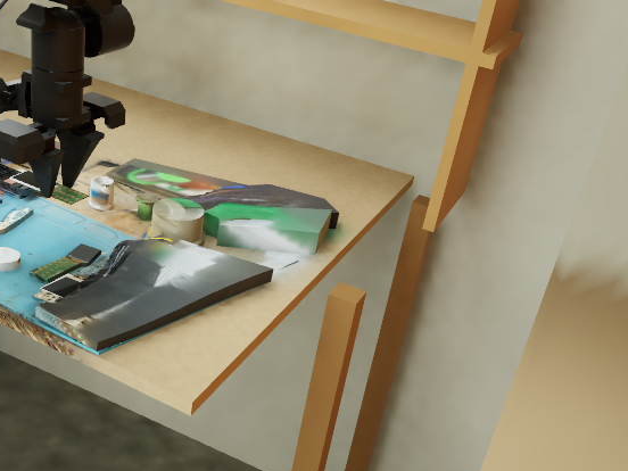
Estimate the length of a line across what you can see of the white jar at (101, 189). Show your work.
True span ≈ 4.9 cm
Edges: (101, 176), (101, 211)
Span in pixels = 211 − 176 = 35 px
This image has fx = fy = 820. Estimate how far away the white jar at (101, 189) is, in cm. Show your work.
Depth = focal length × true span / span in pixels = 820 × 4.9 / 35 = 114.8 cm
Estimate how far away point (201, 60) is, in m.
1.556
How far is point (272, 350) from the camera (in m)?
1.757
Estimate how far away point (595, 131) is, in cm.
129.5
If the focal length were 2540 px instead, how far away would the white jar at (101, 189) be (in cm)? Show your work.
Depth = focal length × true span / span in pixels = 2540 × 4.9 / 35 = 355.6 cm
